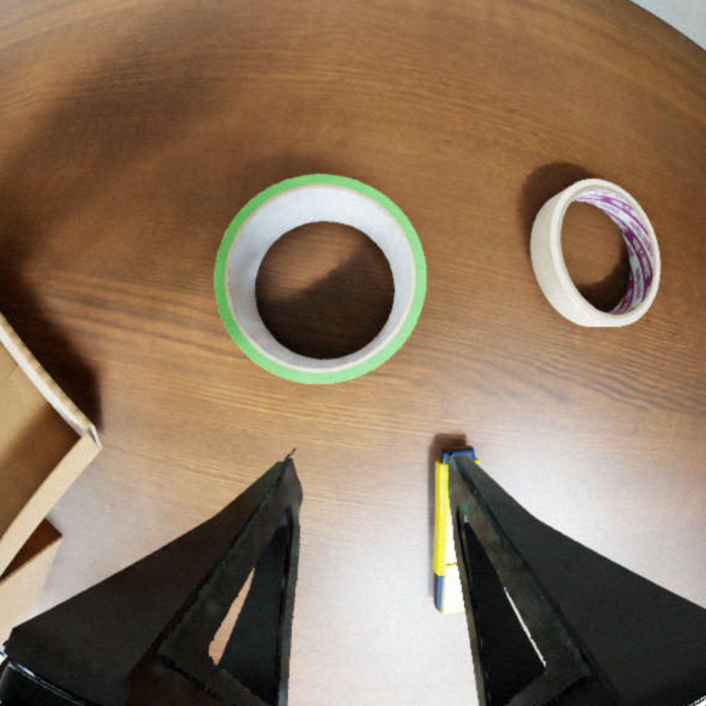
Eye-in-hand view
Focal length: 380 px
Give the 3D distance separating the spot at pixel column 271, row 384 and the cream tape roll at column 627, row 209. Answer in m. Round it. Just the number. 0.24
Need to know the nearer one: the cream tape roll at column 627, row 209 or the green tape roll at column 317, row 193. green tape roll
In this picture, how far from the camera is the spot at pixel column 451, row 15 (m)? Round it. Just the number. 0.19
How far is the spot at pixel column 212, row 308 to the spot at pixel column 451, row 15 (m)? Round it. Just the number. 0.27
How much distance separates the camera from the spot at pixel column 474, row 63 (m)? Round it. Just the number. 0.20
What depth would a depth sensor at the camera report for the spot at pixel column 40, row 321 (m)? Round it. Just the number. 0.20
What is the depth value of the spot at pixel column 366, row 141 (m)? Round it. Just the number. 0.20
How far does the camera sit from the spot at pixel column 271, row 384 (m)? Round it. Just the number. 0.20
